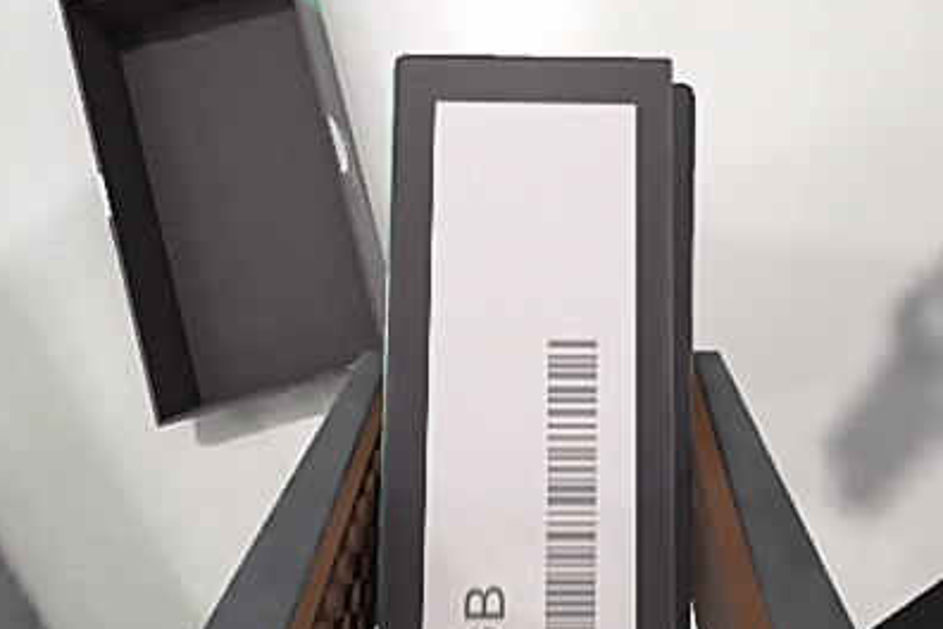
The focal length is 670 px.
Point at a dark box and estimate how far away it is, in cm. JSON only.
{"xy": [513, 277], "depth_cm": 8.6}
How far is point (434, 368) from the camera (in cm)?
8.5
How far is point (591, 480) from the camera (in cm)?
8.5
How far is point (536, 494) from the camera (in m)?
0.08
